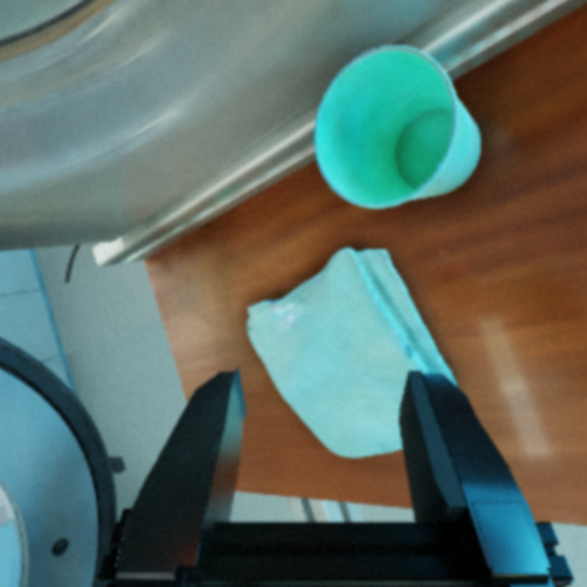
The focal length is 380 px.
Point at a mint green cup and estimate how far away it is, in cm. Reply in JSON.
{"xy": [396, 91], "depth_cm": 14.6}
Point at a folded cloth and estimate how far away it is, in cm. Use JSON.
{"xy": [330, 370], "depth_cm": 21.5}
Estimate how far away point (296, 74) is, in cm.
13.4
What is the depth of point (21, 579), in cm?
16.8
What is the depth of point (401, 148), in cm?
18.0
